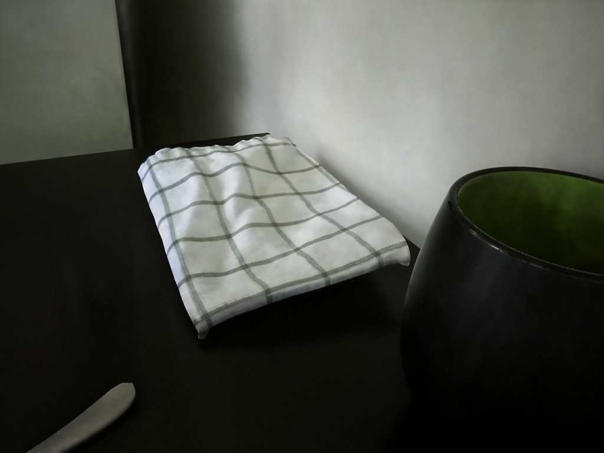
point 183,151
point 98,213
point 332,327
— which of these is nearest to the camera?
point 332,327

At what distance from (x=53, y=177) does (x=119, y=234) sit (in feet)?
0.436

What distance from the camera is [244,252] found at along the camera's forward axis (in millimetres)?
327

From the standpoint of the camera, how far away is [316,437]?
22.2 cm

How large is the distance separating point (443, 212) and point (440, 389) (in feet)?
0.210

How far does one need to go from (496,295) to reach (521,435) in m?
0.049

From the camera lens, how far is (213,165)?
0.413 meters

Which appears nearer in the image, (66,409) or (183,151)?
(66,409)

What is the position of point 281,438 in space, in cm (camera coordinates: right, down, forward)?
(-0.9, 9.3, 22.1)

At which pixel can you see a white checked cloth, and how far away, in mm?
(239, 207), 368 mm

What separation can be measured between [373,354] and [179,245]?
5.63 inches

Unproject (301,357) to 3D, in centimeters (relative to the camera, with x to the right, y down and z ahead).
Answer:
(0.0, 6.9, 26.5)

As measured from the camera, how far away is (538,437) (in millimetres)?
164

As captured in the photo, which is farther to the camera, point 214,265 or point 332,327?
point 214,265

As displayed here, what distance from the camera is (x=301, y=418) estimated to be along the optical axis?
9.09 inches

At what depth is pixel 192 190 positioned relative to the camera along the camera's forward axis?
1.255 ft

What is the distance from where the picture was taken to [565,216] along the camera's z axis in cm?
22.5

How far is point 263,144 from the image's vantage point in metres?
0.453
